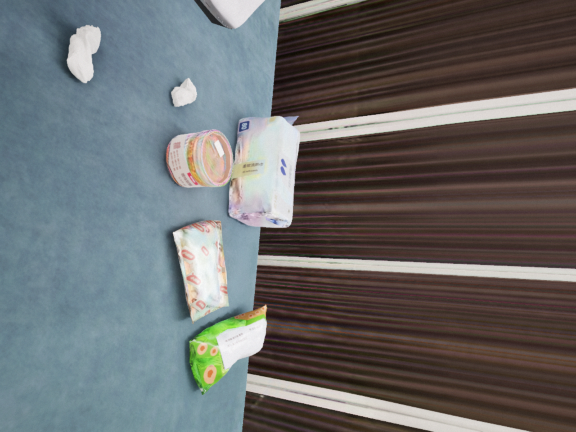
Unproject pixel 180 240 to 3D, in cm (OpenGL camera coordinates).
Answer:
(-15.8, -3.6, -45.8)

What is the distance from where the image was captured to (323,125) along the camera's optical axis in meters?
0.968

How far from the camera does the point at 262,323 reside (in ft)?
1.987

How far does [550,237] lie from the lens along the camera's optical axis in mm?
908

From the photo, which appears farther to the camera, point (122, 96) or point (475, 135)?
point (475, 135)

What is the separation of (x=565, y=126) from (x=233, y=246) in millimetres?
845

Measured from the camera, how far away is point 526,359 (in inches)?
30.89

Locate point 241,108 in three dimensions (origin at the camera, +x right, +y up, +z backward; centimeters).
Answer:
(-9.9, 23.0, -66.3)

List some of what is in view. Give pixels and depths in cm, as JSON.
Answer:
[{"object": "paper scrap", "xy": [87, 43], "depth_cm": 31.8}, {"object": "packet", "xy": [205, 262], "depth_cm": 48.4}, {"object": "bag", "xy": [205, 349], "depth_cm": 49.6}, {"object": "round container", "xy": [189, 176], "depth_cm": 45.1}]

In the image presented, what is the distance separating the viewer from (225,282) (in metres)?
0.529

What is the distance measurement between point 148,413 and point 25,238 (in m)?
0.287

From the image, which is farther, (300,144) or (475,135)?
(300,144)

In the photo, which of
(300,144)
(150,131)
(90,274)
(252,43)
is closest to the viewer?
(90,274)

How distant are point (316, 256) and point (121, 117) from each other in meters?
0.947

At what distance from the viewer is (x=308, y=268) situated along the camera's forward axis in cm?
123.3

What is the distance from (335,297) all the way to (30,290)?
36.07 inches

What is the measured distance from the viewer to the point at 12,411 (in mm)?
279

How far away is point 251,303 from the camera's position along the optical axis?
69.6 cm
